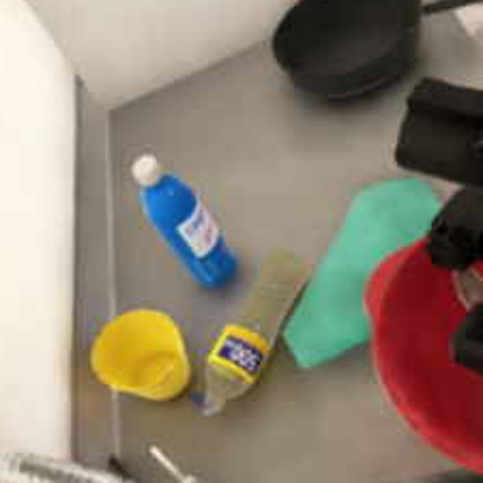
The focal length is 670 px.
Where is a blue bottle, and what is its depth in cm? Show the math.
Position in the image: (202, 262)
Endpoints: (169, 244), (209, 218)
Apparent size = √((209 - 169)² + (244 - 218)²) = 48 px
True size ≈ 5.9 cm
Depth = focal length · true size / apparent size = 670 · 5.9 / 48 = 82.4 cm
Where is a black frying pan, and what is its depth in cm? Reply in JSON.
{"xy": [350, 50], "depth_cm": 101.6}
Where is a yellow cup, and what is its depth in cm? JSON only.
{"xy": [153, 344], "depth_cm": 86.3}
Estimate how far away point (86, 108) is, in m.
1.143
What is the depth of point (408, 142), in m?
0.432
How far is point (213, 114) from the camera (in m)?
1.085
